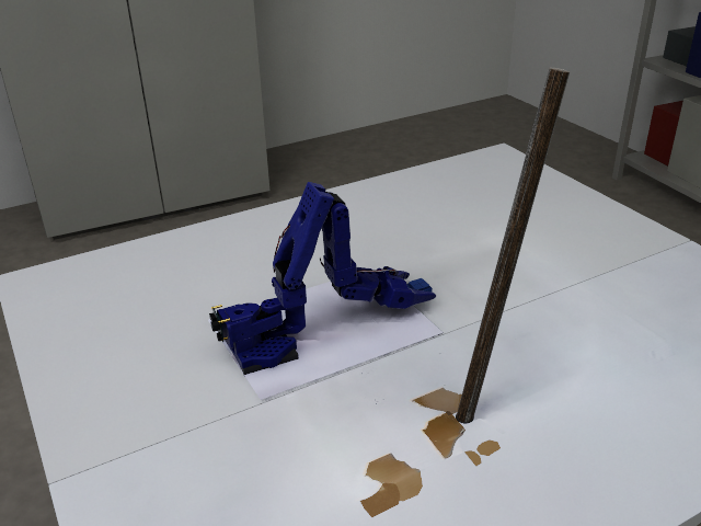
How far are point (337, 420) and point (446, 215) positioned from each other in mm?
590

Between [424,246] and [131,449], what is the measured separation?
0.635 metres

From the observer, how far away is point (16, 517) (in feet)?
5.697

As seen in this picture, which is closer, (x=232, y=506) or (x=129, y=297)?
(x=232, y=506)

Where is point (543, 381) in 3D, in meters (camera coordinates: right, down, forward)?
(0.267, 0.164, 1.008)

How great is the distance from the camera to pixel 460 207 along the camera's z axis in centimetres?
144.7

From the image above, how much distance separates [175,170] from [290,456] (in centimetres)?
214.3

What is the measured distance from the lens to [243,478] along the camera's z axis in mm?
874

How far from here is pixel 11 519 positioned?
5.680 feet

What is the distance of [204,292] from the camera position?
1.212m

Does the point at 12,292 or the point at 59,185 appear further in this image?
the point at 59,185

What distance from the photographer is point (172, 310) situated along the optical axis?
1.168m

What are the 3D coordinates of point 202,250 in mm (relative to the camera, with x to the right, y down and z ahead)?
(-269, -23, 1326)

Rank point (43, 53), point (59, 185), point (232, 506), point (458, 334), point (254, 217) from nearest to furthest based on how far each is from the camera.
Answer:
point (232, 506)
point (458, 334)
point (254, 217)
point (43, 53)
point (59, 185)

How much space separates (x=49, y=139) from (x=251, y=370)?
6.332 ft

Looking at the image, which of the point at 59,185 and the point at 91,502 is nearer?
the point at 91,502

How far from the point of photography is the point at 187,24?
2.619m

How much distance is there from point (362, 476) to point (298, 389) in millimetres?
177

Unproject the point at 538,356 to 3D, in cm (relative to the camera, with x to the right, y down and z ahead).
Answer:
(27.1, 13.5, 105.4)

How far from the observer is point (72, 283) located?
4.074 feet

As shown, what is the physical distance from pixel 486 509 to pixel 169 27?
2.238 metres

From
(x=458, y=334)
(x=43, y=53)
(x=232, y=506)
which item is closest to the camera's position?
(x=232, y=506)

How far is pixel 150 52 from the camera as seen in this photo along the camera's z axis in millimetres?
2611
